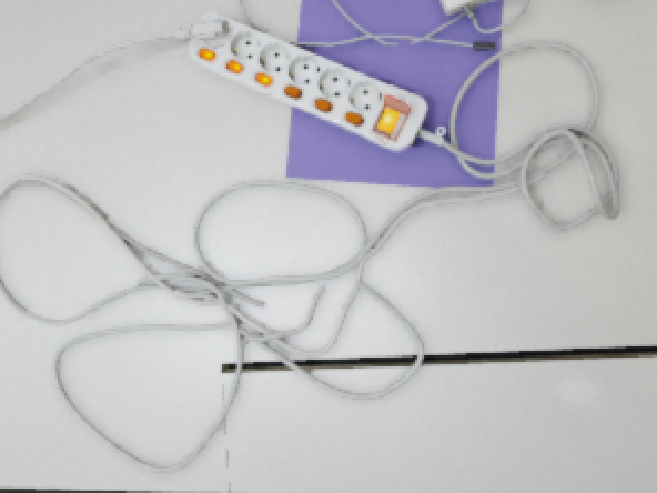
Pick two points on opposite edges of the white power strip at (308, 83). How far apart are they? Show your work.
Real size: about 33.9 cm
Edges: (196, 37), (443, 139)
Apparent size = sqrt((443 - 196)^2 + (139 - 37)^2) = 267 px
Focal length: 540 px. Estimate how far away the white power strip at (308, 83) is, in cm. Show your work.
Depth = focal length * real size / apparent size = 540 * 33.9 / 267 = 68.6 cm
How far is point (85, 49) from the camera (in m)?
0.77
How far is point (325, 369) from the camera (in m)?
0.66
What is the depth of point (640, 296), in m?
0.61
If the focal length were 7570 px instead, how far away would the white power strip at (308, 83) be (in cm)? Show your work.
Depth = focal length * real size / apparent size = 7570 * 33.9 / 267 = 961.1 cm
